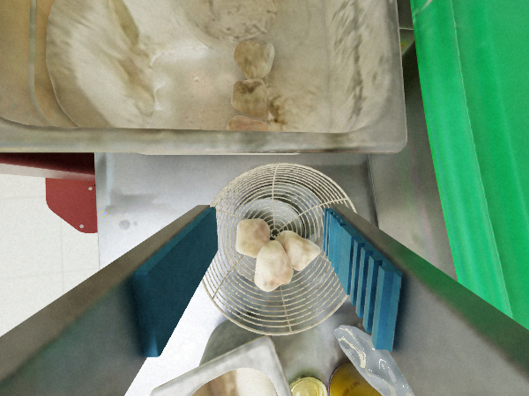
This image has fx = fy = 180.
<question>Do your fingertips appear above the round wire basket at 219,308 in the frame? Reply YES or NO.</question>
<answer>YES.</answer>
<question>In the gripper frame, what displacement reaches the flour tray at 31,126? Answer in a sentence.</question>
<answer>Shift 0.146 m left, 0.051 m up and 0.035 m forward.</answer>
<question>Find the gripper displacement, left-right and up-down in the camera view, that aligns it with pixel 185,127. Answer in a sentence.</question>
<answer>It needs 0.103 m left and 0.065 m up.</answer>
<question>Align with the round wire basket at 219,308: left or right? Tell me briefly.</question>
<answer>Should be left.</answer>
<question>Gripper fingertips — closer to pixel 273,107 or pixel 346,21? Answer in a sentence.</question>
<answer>That would be pixel 273,107.</answer>
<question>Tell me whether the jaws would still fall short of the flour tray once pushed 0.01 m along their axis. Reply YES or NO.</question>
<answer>YES</answer>
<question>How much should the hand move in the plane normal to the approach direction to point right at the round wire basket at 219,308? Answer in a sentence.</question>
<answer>The in-plane displacement from the gripper axis to the round wire basket at 219,308 amounts to 0.047 m left and 0.103 m down.</answer>
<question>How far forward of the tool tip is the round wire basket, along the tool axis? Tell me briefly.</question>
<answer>Still 0.060 m.</answer>
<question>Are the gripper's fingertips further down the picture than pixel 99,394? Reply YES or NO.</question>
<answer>NO.</answer>
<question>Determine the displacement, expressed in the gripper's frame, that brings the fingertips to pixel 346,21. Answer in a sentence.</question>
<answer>The hand-frame displacement from the fingertips to pixel 346,21 is 0.084 m right, 0.180 m up and 0.152 m forward.</answer>
